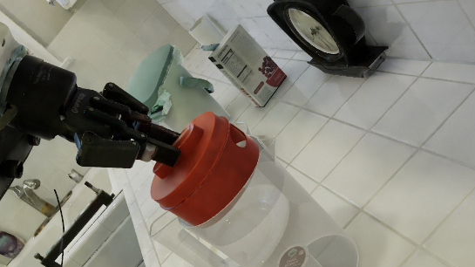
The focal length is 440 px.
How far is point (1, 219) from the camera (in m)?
2.00
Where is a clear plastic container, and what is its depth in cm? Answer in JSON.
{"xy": [305, 266], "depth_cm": 50.4}
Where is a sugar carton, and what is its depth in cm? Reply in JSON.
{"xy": [254, 71], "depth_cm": 100.7}
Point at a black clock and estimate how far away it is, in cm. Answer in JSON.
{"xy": [307, 0], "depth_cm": 71.4}
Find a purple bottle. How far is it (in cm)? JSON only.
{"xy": [5, 243], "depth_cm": 199.1}
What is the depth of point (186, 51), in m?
1.97
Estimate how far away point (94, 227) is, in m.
1.45
